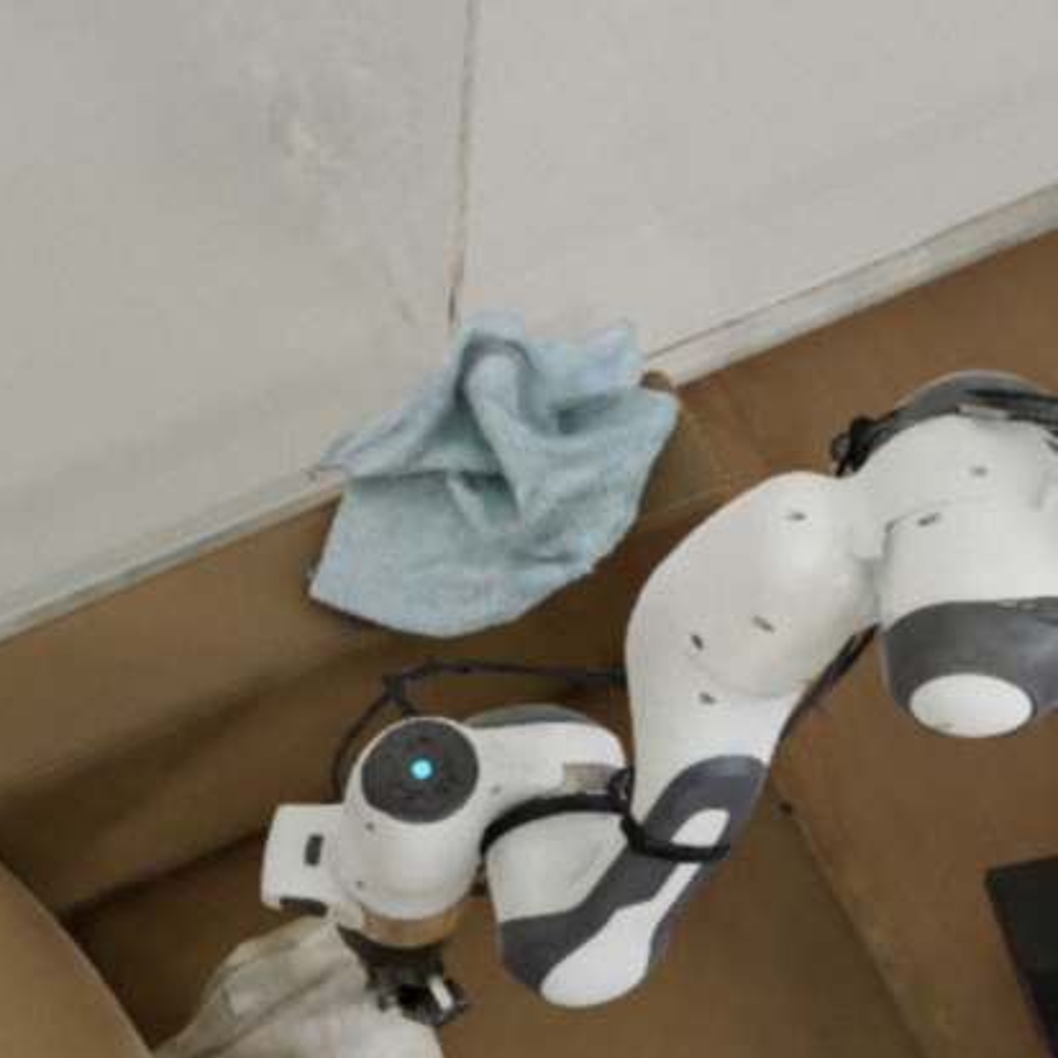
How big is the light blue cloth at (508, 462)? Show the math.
Actual size ≈ 27.1 cm
Edges: (350, 612), (634, 345)
Size in pixels = √((634 − 350)² + (612 − 345)²) = 390 px
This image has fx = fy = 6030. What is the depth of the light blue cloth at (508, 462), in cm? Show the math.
Depth = focal length × actual size / size in pixels = 6030 × 27.1 / 390 = 419.0 cm
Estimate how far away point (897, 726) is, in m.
4.697
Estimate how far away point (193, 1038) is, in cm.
401.5
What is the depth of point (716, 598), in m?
3.434
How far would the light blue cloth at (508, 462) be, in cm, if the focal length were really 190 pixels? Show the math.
Depth = focal length × actual size / size in pixels = 190 × 27.1 / 390 = 13.2 cm
